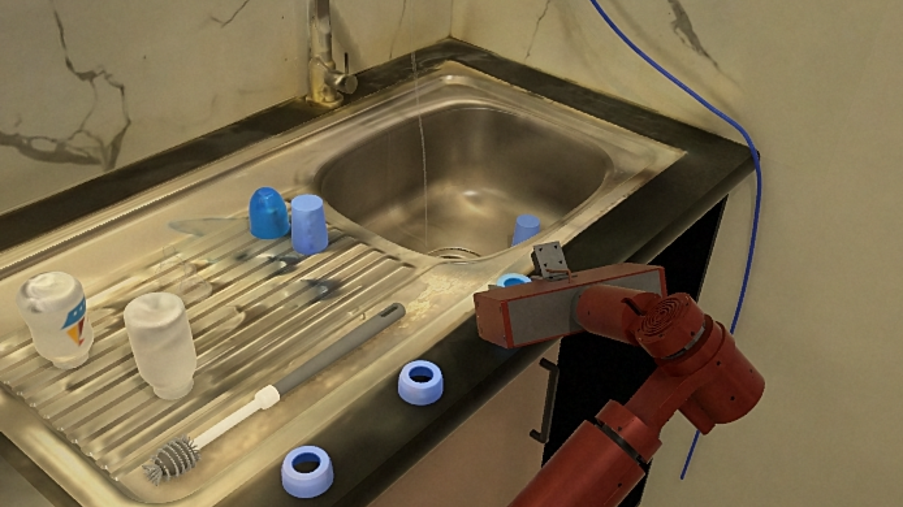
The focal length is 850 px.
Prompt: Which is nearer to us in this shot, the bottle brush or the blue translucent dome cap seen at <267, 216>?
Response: the bottle brush

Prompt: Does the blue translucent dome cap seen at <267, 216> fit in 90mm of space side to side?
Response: yes

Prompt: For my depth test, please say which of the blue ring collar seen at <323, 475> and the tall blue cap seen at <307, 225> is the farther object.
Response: the tall blue cap

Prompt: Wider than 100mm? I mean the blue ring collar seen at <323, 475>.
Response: no

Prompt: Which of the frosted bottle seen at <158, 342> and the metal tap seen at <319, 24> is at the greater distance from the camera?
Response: the metal tap

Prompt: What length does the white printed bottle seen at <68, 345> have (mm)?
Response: around 99mm

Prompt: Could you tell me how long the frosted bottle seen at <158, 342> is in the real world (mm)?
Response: around 107mm

